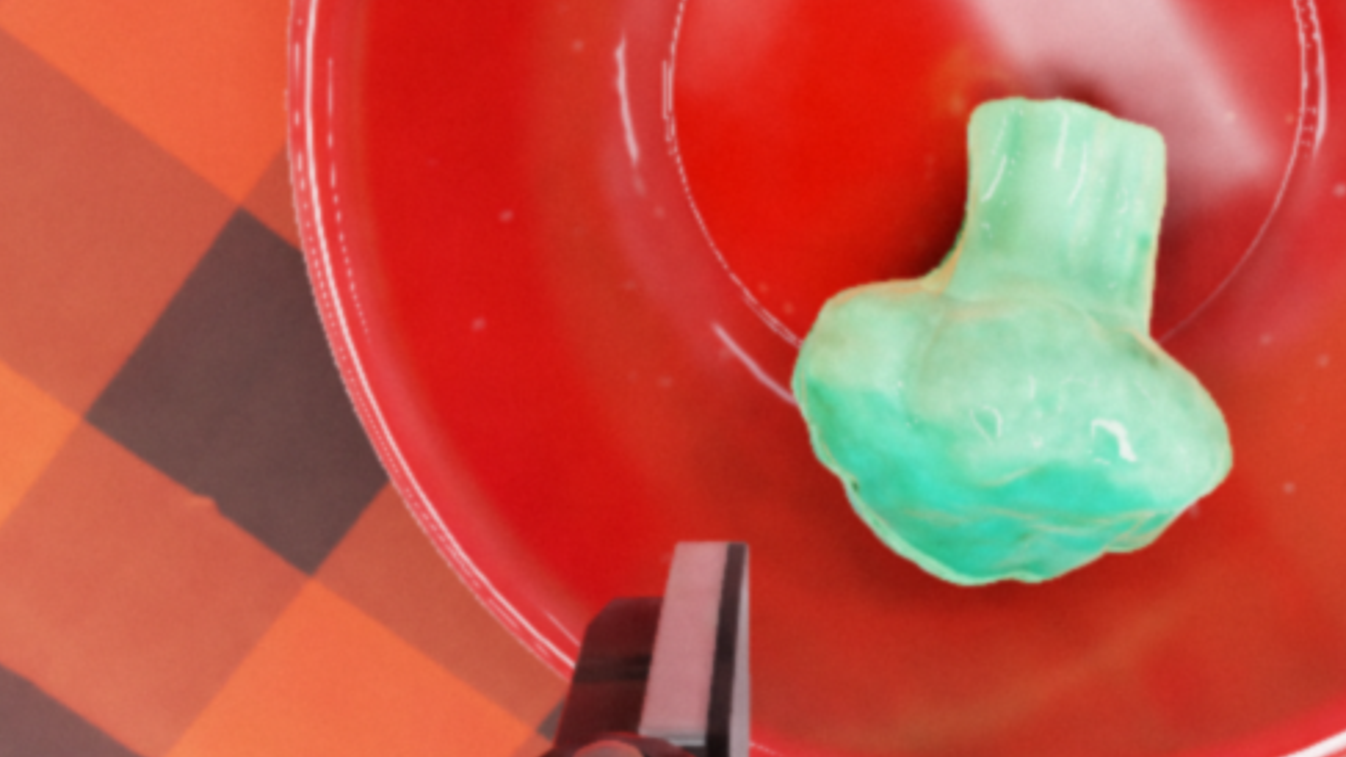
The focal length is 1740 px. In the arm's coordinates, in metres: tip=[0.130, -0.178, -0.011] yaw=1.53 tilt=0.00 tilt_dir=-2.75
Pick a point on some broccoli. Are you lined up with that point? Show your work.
Broccoli: pixel (1068, 457)
Spot straight below the gripper: (1051, 469)
Offset right in the image ~ 0.002 m
Offset up in the image ~ 0.002 m
Image right, in the arm's axes = (cos(yaw), sin(yaw)) = (cos(1.53), sin(1.53)) = (0.041, 0.999)
Image up, in the arm's axes = (-sin(yaw), cos(yaw)) = (-0.999, 0.041)
Move = offset right * image right + offset up * image up = 0.002 * (0.041, 0.999) + 0.002 * (-0.999, 0.041) = (-0.002, 0.002) m
New position = tip + move = (0.130, -0.178) + (-0.002, 0.002) = (0.128, -0.176) m
Distance to move = sqrt((-0.002)**2 + 0.002**2) = 0.003 m
Lined up (within 0.02 m)? 0.003 < 0.02, so yes
